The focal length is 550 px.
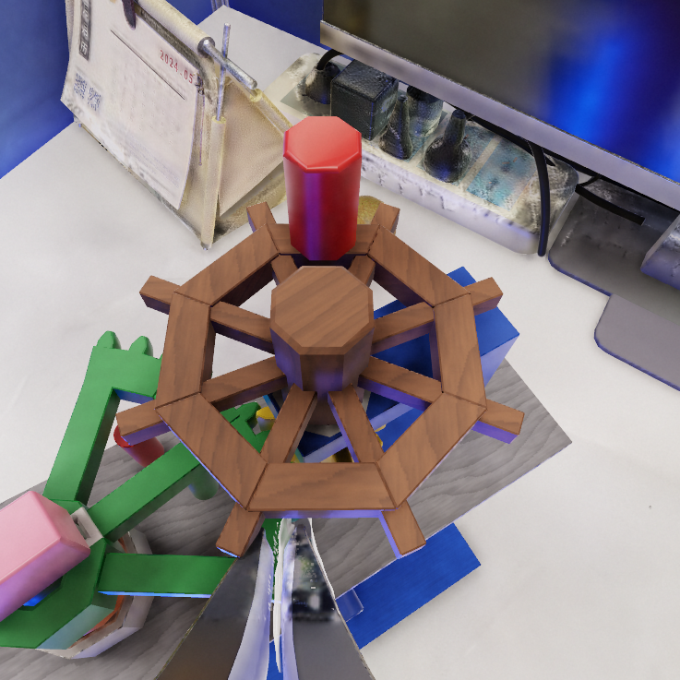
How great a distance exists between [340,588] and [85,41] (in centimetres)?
45.4

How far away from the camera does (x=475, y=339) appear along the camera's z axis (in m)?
0.11

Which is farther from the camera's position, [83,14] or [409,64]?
[83,14]

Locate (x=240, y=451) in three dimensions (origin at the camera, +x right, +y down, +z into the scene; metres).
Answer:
(-0.018, 0.020, 0.100)

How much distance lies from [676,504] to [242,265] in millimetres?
369

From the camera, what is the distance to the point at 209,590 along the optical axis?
12.3 cm

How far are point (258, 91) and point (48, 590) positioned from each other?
0.33m

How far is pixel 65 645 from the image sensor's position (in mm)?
127

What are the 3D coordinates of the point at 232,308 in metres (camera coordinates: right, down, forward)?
(-0.022, -0.007, 0.115)

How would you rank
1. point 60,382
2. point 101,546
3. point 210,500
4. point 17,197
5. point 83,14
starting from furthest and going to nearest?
point 17,197
point 83,14
point 60,382
point 210,500
point 101,546

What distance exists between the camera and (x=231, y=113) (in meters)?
0.37

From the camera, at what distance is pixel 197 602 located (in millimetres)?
160

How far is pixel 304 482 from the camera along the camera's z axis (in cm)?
9.7

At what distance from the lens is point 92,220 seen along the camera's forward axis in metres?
0.46

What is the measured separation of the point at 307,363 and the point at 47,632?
0.269 ft

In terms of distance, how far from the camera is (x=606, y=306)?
1.410ft
